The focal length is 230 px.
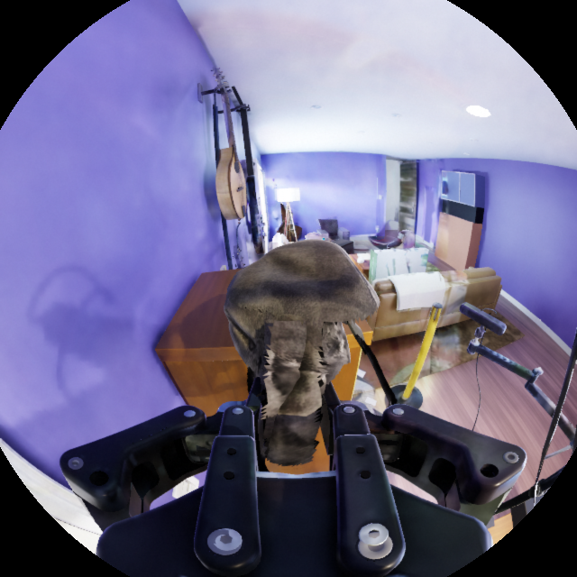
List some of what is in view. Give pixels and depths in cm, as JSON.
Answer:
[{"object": "mandolin", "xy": [236, 192], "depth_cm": 83.4}, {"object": "brown hat", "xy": [283, 288], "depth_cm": 11.9}, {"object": "barrier post", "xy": [407, 389], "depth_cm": 163.4}]

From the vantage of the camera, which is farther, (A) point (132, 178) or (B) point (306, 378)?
(A) point (132, 178)

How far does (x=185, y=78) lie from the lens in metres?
0.484

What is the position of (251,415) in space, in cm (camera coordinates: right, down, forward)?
(-1.4, 4.7, 7.5)

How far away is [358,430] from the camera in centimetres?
6.2

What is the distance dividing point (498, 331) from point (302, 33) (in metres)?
1.401

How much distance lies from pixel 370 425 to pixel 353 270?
89mm

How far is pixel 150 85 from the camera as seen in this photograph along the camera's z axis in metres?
0.307

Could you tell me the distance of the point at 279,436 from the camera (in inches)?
3.28

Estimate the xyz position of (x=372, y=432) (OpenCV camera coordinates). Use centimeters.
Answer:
(3.1, 5.3, 6.8)

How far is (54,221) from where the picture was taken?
0.160m

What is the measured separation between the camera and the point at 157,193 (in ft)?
1.434

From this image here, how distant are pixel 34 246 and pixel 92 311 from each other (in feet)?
0.421

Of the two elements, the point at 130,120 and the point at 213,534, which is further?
the point at 130,120

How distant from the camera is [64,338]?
0.173m

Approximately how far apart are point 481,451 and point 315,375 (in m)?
0.070

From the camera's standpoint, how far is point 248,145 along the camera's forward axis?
980 mm

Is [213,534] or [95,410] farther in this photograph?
[95,410]
